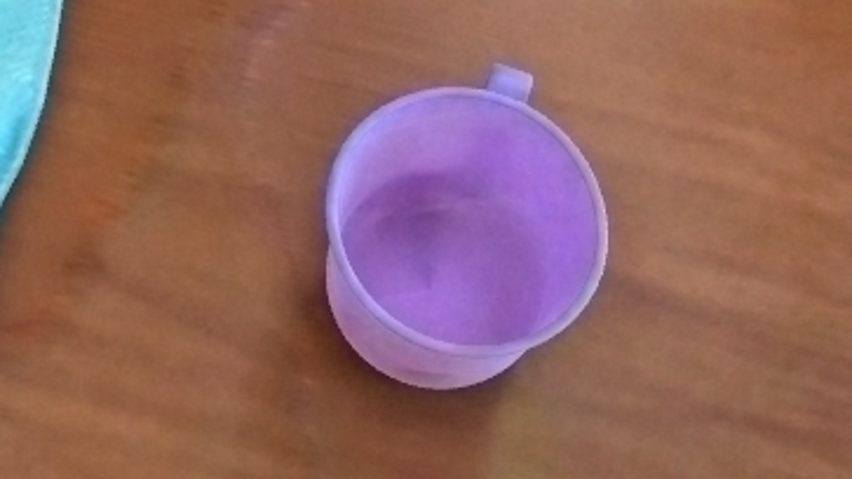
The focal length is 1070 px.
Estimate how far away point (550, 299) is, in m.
0.21
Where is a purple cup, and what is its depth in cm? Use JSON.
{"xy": [501, 266], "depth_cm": 23.8}
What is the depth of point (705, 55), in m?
0.27
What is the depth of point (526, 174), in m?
0.22
